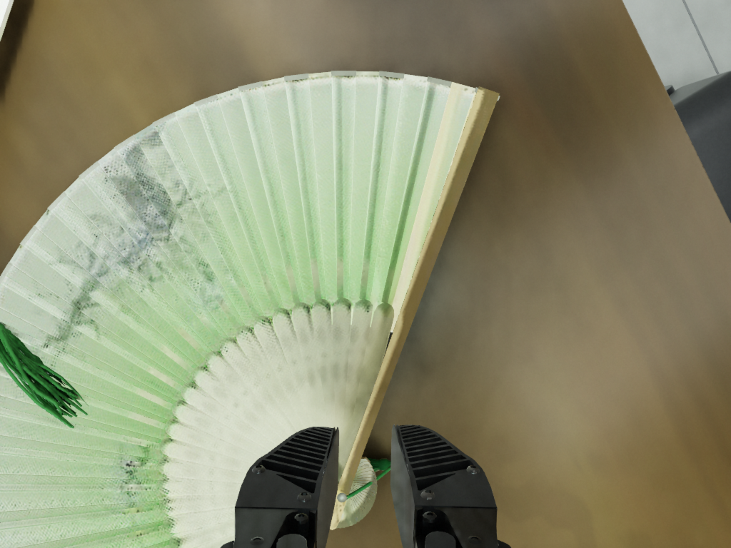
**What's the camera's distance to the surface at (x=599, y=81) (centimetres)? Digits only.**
26.5

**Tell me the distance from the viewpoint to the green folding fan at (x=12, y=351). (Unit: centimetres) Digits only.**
25.7

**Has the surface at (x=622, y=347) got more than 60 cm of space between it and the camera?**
Nope.

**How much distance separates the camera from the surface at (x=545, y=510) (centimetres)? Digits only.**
29.7

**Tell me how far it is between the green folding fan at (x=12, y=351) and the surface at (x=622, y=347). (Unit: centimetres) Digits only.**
29.7

